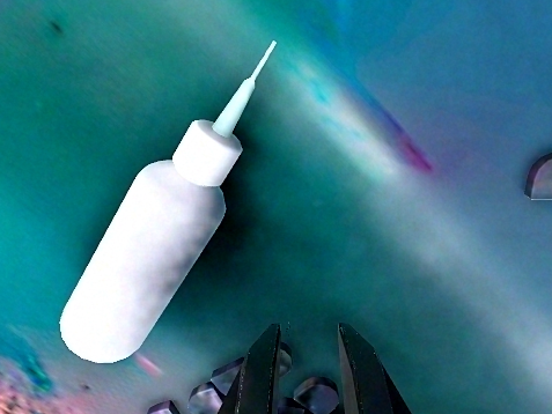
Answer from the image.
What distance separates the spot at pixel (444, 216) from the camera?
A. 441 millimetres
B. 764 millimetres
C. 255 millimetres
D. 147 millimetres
D
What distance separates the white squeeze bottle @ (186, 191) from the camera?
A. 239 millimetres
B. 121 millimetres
B
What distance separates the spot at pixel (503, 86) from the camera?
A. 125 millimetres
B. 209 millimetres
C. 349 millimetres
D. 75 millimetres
A
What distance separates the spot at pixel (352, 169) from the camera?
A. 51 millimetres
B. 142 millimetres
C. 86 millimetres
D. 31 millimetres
B
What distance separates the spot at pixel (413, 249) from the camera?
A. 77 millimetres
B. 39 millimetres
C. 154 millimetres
C
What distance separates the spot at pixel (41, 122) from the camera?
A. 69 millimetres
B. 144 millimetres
B
